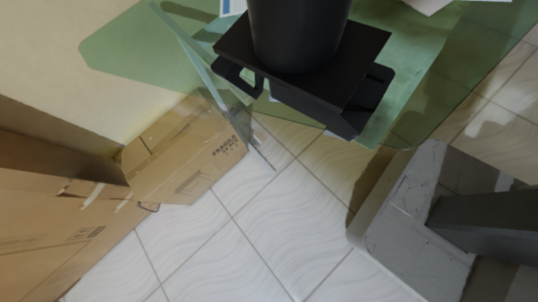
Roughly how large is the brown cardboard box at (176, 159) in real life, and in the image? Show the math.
Real size ≈ 42.9 cm
Opposite edges: (135, 194), (226, 119)
Size in pixels = √((226 - 135)² + (194 - 119)²) = 118 px
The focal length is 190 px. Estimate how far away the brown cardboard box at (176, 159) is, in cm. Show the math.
Distance from the camera = focal length × real size / size in pixels = 190 × 42.9 / 118 = 69.1 cm
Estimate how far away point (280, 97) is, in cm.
14.1
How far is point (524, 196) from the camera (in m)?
0.400
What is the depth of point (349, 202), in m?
0.883
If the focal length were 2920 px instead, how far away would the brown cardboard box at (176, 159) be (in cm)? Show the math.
Distance from the camera = focal length × real size / size in pixels = 2920 × 42.9 / 118 = 1061.6 cm
